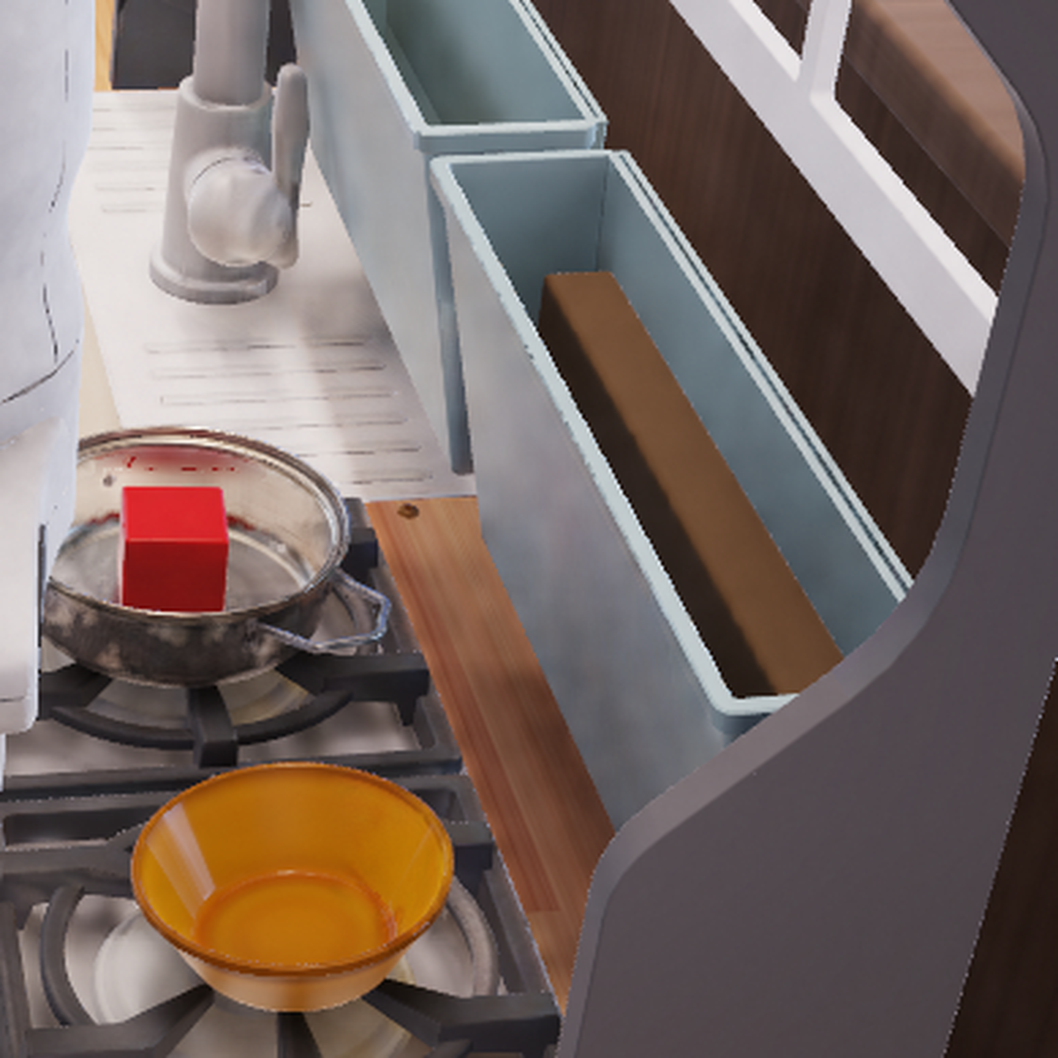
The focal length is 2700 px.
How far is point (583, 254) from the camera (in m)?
0.753
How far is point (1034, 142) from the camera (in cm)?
45.8
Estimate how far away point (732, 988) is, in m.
0.560
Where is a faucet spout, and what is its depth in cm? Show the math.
Pixel: (221, 17)
Endpoints: (198, 7), (269, 12)
Size in the image = √((269 - 198)² + (12 - 7)²) = 71 px
True size ≈ 2.5 cm
Distance from the camera = focal length × true size / size in the image = 2700 × 2.5 / 71 = 95.1 cm
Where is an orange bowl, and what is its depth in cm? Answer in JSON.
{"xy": [322, 855], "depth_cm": 68.9}
